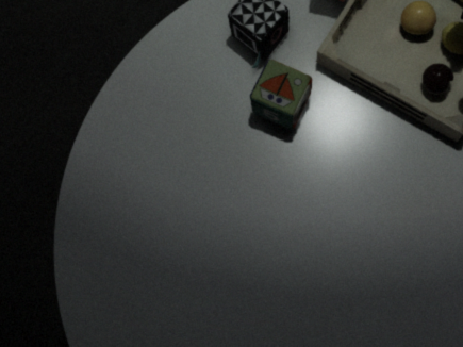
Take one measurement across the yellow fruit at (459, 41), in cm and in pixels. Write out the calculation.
Physical size ≈ 5.3 cm
Edge pixels: (459, 22), (459, 54)
Size in the image = 54 − 22 = 32 px
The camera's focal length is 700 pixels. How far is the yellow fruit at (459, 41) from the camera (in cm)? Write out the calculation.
Depth = focal length × physical size / size in the image = 700 × 5.3 / 32 = 115.9 cm
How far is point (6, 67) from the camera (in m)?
1.931
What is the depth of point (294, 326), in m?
1.116
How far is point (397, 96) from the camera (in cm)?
115.0
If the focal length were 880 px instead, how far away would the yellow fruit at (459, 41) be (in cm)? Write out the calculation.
Depth = focal length × physical size / size in the image = 880 × 5.3 / 32 = 145.8 cm
